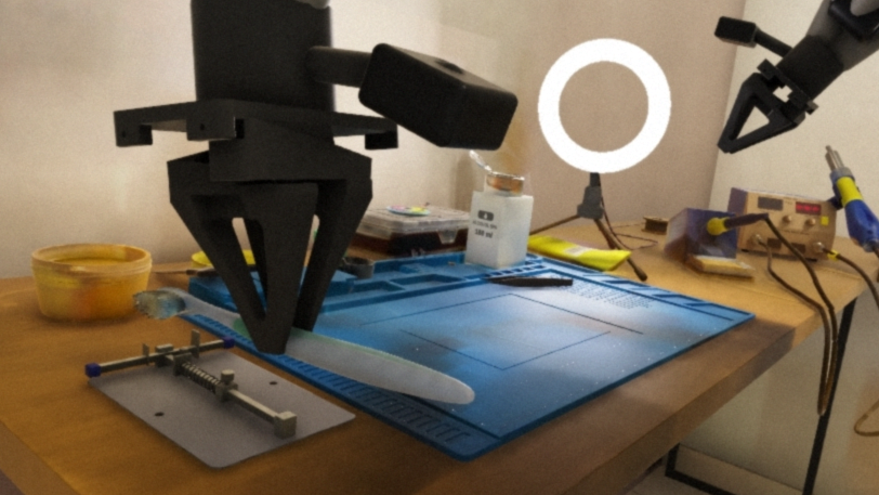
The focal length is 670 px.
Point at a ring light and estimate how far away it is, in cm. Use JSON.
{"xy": [659, 91], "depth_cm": 79.5}
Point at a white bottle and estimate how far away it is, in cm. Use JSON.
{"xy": [508, 235], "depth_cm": 72.1}
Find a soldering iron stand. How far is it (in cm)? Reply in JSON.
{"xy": [698, 242], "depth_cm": 92.4}
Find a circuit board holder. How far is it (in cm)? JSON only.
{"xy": [247, 415], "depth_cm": 33.1}
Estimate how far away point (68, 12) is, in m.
0.513
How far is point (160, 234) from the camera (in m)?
0.607
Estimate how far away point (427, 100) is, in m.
0.219
